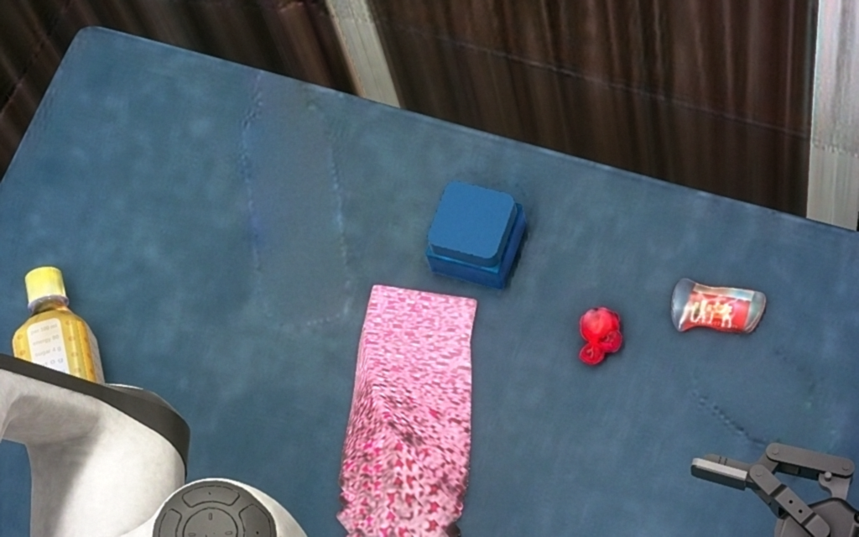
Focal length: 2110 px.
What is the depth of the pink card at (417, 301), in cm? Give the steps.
Physical span ≈ 8.6 cm
Endpoints: (370, 297), (476, 307)
Apparent span = √((476 − 370)² + (307 − 297)²) = 106 px
Depth = focal length × physical span / apparent span = 2110 × 8.6 / 106 = 171.2 cm
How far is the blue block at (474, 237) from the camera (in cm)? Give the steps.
Physical span ≈ 7.7 cm
Endpoints: (463, 280), (487, 188)
Apparent span = √((487 − 463)² + (280 − 188)²) = 95 px
Depth = focal length × physical span / apparent span = 2110 × 7.7 / 95 = 171.0 cm
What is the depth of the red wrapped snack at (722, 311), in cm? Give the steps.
Physical span ≈ 7.0 cm
Endpoints: (670, 302), (759, 318)
Apparent span = √((759 − 670)² + (318 − 302)²) = 90 px
Depth = focal length × physical span / apparent span = 2110 × 7.0 / 90 = 164.1 cm
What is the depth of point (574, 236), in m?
1.690
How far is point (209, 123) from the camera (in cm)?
178.1
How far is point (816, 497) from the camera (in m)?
1.572
